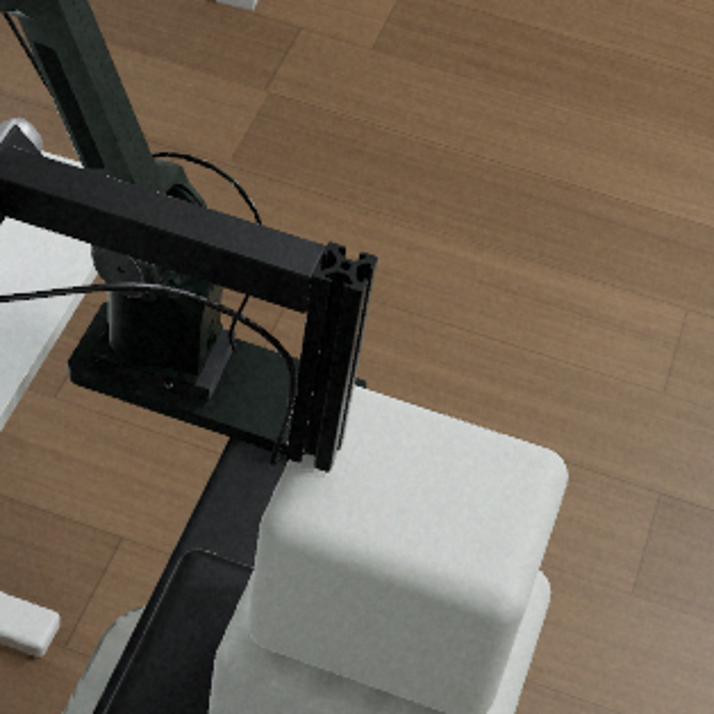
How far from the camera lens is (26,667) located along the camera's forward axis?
2.292 meters

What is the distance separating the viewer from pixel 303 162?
9.784 feet

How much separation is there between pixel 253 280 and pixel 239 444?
0.557 meters

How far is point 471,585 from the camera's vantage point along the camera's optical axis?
1.094 meters

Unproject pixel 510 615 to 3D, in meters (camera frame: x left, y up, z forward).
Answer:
(-0.091, -0.154, 1.094)

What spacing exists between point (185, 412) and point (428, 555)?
20.33 inches

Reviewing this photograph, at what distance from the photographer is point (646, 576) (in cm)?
251.0

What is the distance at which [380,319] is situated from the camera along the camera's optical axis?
9.086ft

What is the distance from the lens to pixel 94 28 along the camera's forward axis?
1.405 metres

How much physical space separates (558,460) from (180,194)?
18.95 inches

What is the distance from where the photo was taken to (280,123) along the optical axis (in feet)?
9.970

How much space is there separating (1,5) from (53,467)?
122.4 centimetres

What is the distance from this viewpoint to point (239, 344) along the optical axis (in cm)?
163.4

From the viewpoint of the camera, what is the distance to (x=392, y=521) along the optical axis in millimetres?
1116

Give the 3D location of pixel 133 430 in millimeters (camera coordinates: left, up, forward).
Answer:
(316, -104, 2567)

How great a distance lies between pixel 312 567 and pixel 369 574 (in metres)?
0.037

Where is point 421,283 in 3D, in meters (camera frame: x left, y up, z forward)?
(-0.099, 0.114, 2.831)
